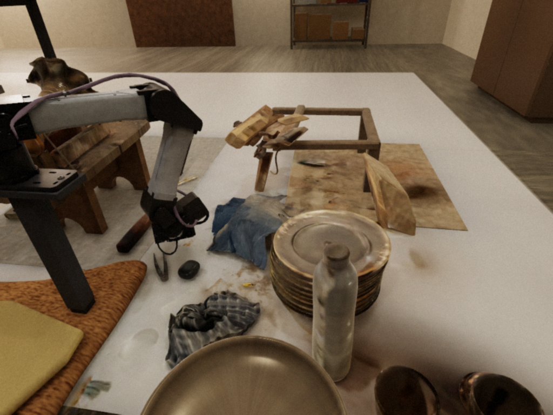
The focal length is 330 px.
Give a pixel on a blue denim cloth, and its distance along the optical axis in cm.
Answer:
[260, 212], 107.2 cm

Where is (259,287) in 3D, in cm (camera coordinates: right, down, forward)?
(-4.7, 21.8, 91.4)

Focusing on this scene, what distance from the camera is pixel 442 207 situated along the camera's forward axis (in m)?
1.216

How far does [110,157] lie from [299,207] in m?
0.669

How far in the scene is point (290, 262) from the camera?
761 millimetres

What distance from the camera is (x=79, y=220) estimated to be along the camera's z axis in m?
1.108

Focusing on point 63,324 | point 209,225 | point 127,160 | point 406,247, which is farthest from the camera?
point 127,160

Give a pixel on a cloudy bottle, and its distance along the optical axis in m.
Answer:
(339, 295), 0.555 m

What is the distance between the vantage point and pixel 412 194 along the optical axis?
4.246 feet

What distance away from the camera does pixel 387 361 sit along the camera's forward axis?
28.42 inches

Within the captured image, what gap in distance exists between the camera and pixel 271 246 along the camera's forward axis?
33.14 inches

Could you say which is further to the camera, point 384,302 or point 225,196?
point 225,196

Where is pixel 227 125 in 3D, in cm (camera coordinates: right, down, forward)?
(-29.9, -50.0, 203.8)

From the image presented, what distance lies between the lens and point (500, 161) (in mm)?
1520

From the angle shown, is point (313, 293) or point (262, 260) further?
point (262, 260)

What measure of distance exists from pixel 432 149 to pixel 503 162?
300 mm

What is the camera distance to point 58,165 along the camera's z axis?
3.262 ft

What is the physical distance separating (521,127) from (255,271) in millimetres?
1823

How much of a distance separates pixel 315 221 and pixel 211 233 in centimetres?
39.6
